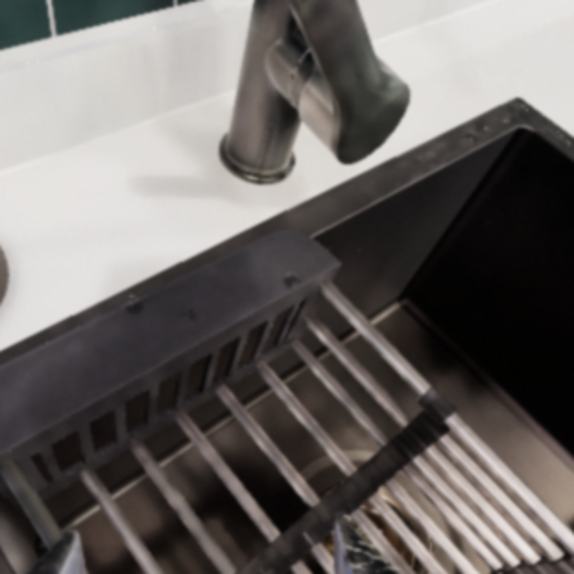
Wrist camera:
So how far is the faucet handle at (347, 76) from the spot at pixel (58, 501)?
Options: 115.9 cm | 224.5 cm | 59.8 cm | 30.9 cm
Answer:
30.9 cm
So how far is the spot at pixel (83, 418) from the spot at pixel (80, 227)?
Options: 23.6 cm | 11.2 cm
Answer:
11.2 cm
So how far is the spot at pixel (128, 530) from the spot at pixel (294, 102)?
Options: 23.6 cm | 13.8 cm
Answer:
23.6 cm
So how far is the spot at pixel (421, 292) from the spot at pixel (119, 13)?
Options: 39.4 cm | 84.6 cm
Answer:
39.4 cm
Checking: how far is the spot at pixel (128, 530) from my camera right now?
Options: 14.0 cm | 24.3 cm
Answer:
24.3 cm
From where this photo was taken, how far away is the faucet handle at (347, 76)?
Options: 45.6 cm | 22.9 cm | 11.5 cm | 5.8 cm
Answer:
22.9 cm
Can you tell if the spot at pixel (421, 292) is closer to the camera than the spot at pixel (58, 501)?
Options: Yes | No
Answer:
No
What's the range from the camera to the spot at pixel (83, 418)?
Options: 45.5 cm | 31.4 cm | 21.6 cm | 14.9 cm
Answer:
21.6 cm
